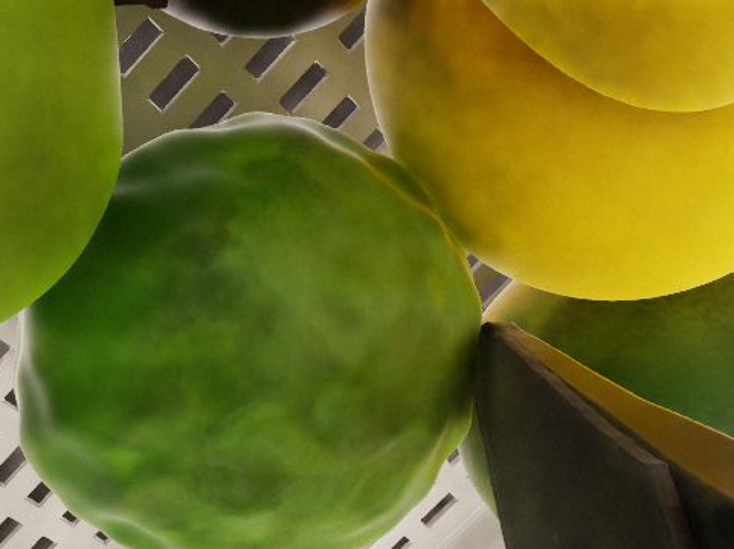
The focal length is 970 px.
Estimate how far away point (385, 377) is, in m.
0.134
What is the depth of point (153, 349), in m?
0.128
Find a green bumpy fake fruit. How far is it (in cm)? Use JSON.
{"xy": [324, 337], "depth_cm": 12.9}
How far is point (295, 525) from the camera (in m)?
0.141
